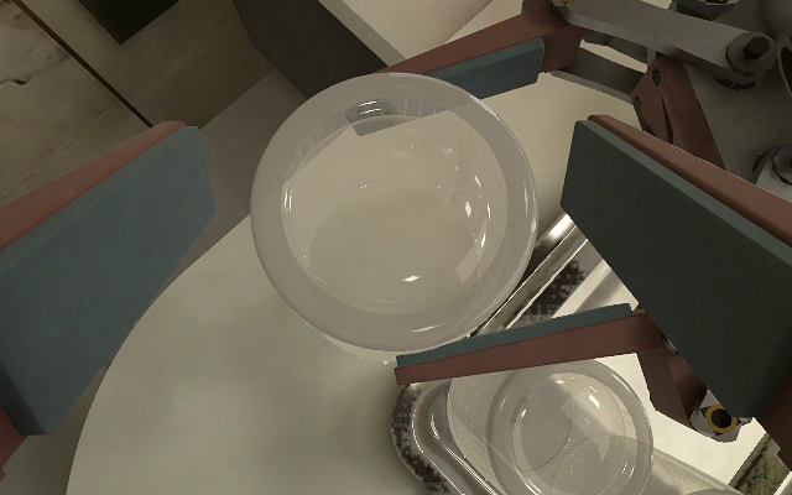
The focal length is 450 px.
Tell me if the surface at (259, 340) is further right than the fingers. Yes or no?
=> no
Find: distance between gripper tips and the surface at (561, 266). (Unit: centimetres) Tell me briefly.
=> The gap is 22.1 centimetres.
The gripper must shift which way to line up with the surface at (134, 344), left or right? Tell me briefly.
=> My answer: left.
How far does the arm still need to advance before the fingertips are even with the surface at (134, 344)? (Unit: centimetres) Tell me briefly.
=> Roughly 11.3 centimetres ahead of the tips.
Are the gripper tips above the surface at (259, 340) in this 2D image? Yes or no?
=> Yes.
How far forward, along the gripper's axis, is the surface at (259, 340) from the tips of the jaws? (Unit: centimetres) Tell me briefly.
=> Around 11.4 centimetres to go.
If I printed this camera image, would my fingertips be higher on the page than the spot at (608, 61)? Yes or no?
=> No.
